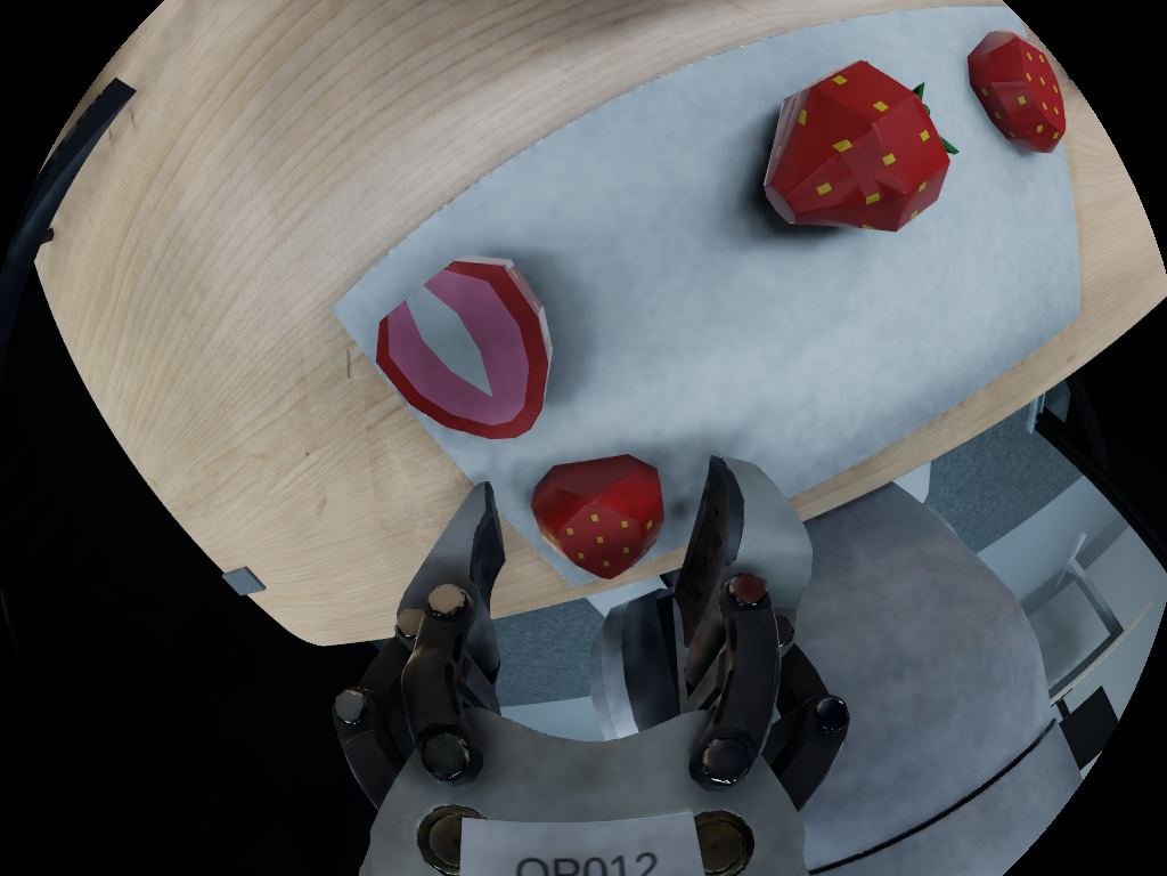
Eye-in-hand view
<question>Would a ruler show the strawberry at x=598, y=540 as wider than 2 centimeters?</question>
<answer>Yep.</answer>
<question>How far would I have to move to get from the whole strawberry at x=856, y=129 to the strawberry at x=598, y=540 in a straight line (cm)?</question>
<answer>The real-world distance between the whole strawberry at x=856, y=129 and the strawberry at x=598, y=540 is approximately 12.1 centimeters.</answer>
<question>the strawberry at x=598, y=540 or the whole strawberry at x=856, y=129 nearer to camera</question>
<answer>Of the strawberry at x=598, y=540 and the whole strawberry at x=856, y=129, the one in front from the camera's view is the whole strawberry.</answer>
